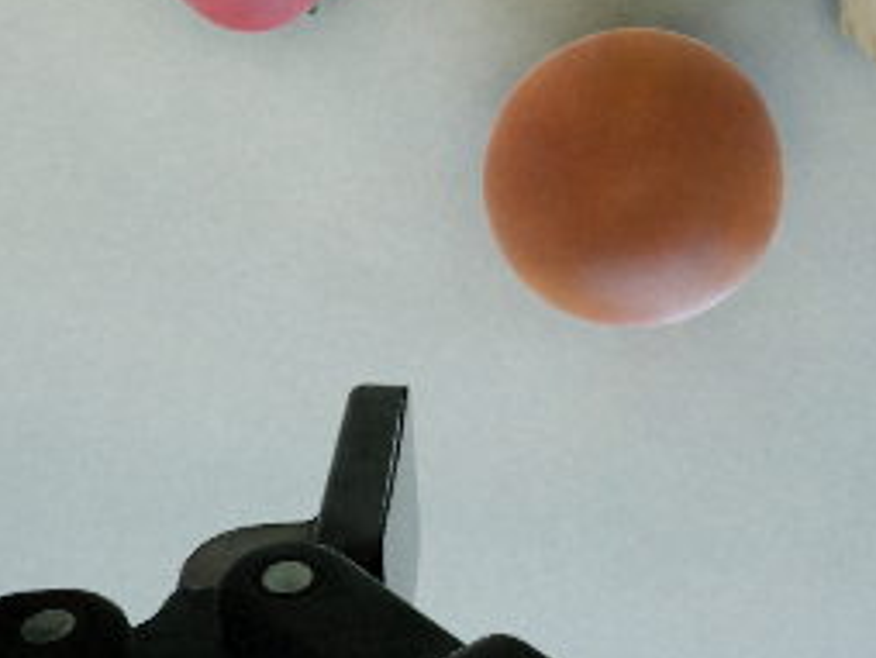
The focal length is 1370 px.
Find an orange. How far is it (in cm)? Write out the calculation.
Location: (653, 153)
Edges: (482, 177), (785, 177)
Apparent size = 785 - 482 = 303 px
True size ~ 6.9 cm
Depth = focal length * true size / apparent size = 1370 * 6.9 / 303 = 31.2 cm
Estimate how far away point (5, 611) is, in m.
0.109
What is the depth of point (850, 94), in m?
0.354
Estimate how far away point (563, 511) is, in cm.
40.6
